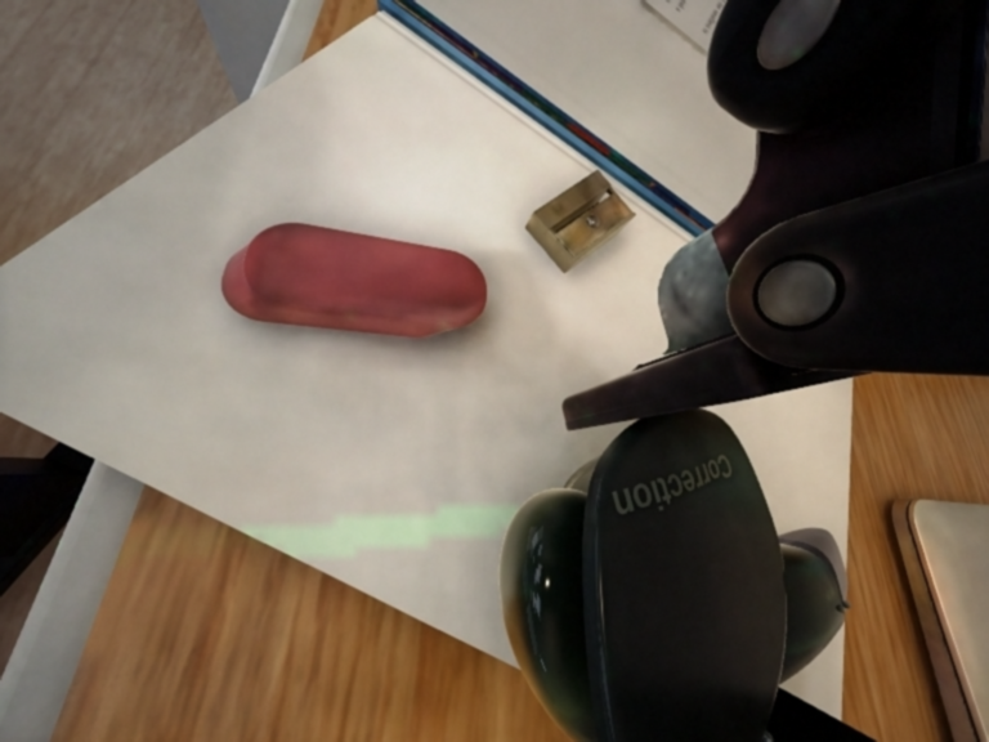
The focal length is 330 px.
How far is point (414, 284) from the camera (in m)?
0.077
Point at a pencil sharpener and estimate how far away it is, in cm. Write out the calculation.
Location: (567, 218)
Endpoints: (542, 248), (615, 193)
Size in the image = √((615 − 542)² + (248 − 193)²) = 91 px
True size ≈ 3.1 cm
Depth = focal length × true size / size in the image = 330 × 3.1 / 91 = 11.2 cm
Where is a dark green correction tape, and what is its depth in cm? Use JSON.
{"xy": [698, 643], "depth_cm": 4.0}
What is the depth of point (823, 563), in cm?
6.4
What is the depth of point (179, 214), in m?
0.077
